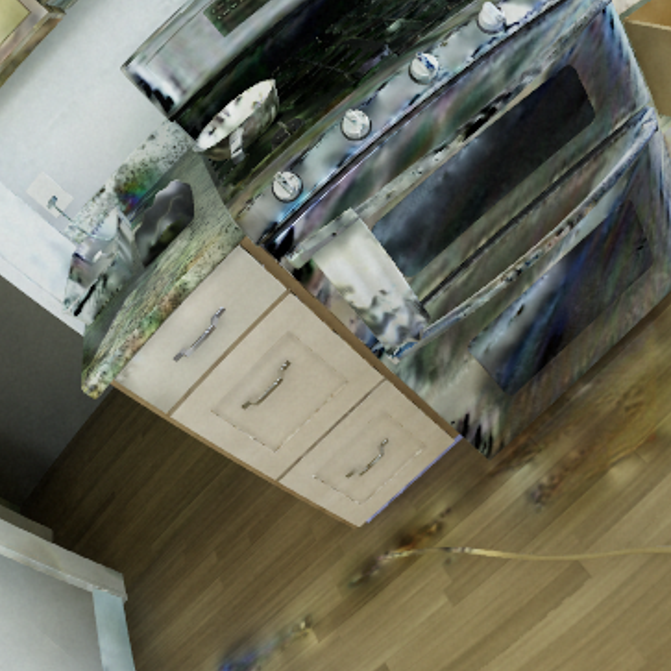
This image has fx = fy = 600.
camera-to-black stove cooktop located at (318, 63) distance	3.7 feet
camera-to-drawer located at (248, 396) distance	3.8 feet
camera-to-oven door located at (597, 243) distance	3.8 feet
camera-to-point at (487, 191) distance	3.3 feet
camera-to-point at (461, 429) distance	4.3 feet
